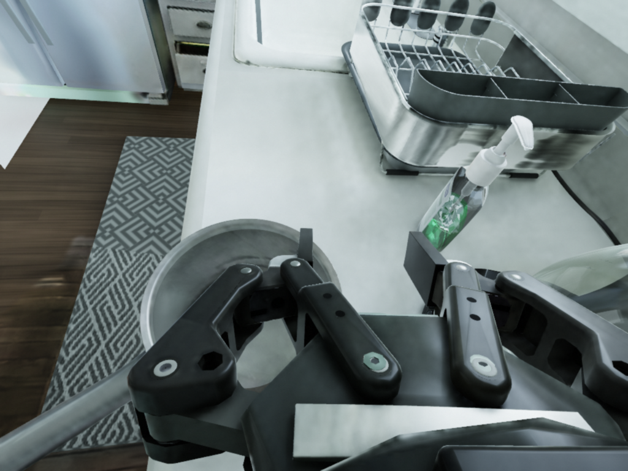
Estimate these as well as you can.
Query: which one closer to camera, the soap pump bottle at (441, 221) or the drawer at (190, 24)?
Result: the soap pump bottle
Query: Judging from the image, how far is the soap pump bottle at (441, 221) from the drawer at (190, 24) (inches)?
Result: roughly 75 in
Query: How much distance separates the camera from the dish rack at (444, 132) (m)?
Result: roughly 0.36 m
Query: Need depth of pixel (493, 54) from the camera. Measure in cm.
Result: roughly 70 cm
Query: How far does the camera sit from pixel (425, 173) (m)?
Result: roughly 0.48 m
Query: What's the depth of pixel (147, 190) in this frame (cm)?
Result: roughly 150 cm
